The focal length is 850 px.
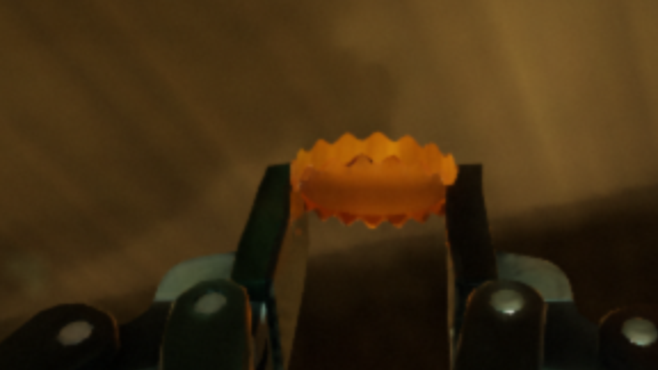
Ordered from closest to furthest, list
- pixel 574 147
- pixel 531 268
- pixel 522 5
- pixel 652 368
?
pixel 652 368, pixel 531 268, pixel 522 5, pixel 574 147

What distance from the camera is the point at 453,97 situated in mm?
248

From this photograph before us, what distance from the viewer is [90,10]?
23.3 cm

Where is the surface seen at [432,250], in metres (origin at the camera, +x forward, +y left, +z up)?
(0.312, -0.038, -0.024)

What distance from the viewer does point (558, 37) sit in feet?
0.744

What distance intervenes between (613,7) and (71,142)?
0.555ft

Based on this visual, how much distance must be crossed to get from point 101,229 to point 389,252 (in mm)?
102

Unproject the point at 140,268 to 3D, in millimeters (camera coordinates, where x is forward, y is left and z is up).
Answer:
(333, 70, -31)

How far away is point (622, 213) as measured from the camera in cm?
28.7

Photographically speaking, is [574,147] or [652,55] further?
[574,147]

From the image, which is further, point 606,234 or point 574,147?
point 606,234

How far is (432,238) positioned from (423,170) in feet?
0.519

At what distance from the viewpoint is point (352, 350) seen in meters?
0.376

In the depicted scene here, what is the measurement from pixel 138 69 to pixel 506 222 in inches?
5.25

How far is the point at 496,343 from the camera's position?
0.382 feet

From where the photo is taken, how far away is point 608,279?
320 mm

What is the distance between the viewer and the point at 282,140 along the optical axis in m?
0.269

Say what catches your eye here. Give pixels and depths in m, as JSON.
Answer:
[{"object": "orange disc", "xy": [366, 165], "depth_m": 0.153}]
